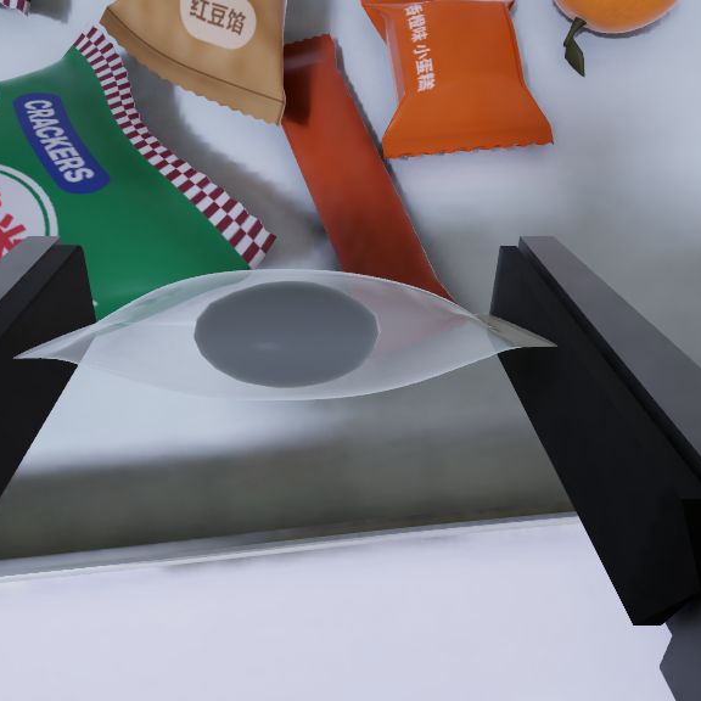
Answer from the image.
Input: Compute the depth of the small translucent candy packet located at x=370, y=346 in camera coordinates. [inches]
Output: 2.5 in
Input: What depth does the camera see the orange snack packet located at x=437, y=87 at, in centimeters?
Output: 19.6 cm
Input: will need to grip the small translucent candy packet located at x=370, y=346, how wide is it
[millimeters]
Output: 14 mm
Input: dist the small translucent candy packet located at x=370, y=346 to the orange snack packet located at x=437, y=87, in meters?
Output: 0.159 m
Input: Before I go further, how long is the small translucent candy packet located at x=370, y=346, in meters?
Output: 0.051 m
